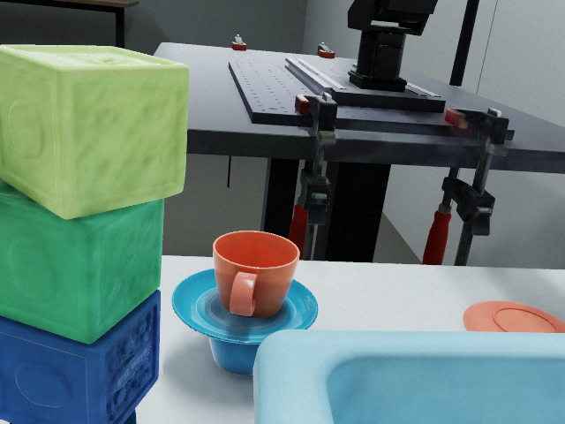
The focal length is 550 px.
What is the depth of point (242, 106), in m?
0.672
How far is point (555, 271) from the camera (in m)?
0.584
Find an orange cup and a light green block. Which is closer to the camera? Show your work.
Orange cup: pixel (243, 260), depth ≈ 39.3 cm
Light green block: pixel (93, 157), depth ≈ 19.4 cm
Comparison: 19.4 < 39.3
Answer: light green block
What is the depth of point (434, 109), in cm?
68.2
